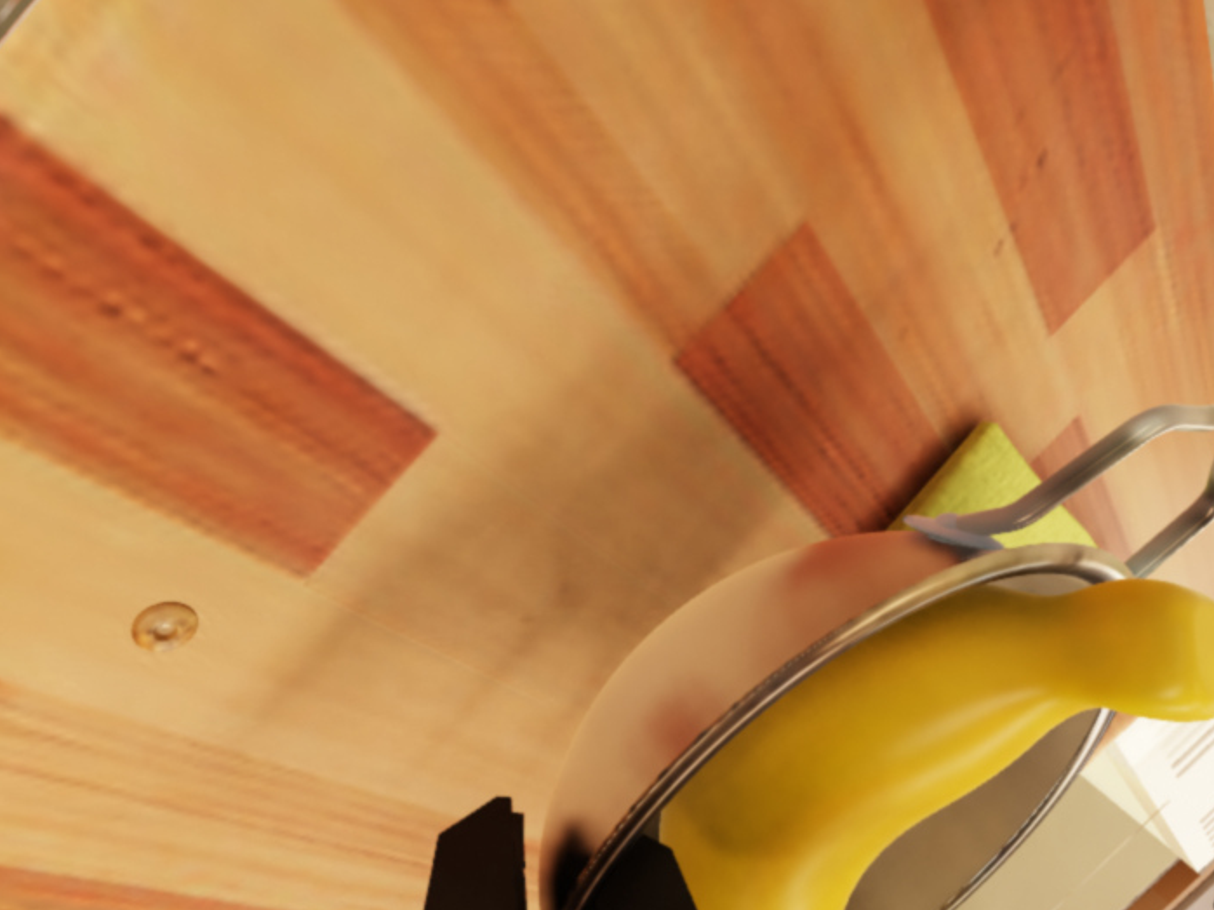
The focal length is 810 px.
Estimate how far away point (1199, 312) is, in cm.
18.3
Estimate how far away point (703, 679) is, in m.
0.088
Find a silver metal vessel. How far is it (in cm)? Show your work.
Location: (802, 623)
Opposite edges: (541, 846), (1185, 405)
Apparent size = sqrt((1185 - 541)^2 + (846 - 405)^2) = 781 px
Real size: about 8.7 cm
Depth = focal length * real size / apparent size = 810 * 8.7 / 781 = 9.0 cm
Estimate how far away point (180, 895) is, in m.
0.135
